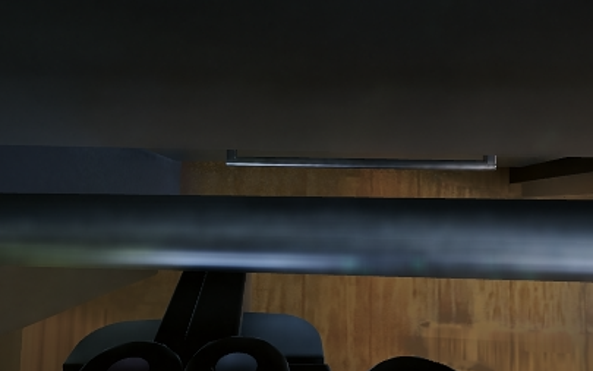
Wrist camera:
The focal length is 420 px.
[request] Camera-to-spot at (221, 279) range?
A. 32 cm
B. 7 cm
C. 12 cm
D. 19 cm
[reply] B
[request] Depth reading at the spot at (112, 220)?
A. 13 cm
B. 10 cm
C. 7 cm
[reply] C
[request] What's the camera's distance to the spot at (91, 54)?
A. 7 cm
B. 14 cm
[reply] A
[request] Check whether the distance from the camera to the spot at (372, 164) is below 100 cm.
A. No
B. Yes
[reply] B
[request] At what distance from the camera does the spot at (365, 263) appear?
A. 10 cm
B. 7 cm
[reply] B
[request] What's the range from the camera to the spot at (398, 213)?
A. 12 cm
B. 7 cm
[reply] B
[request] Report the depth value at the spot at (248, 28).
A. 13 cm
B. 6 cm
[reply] B
